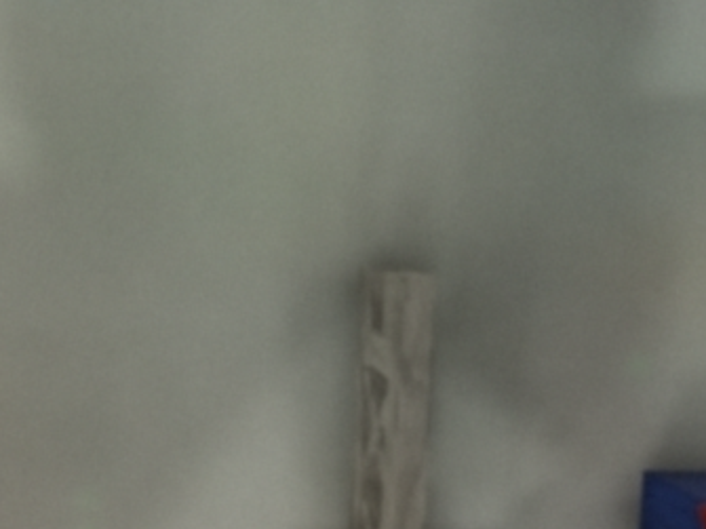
Operator: What's the depth to the trellis at (401, 502)?
A: 0.267 m
B: 0.405 m
C: 0.615 m
D: 0.176 m
Robot: D
Operator: How much distance separates the camera from the surface at (367, 477)?
A: 0.124 m
B: 0.046 m
C: 0.204 m
D: 0.076 m
Robot: C
Operator: For this image, determine the depth of the surface at (386, 321).
A: 0.288 m
B: 0.117 m
C: 0.183 m
D: 0.451 m
Robot: C
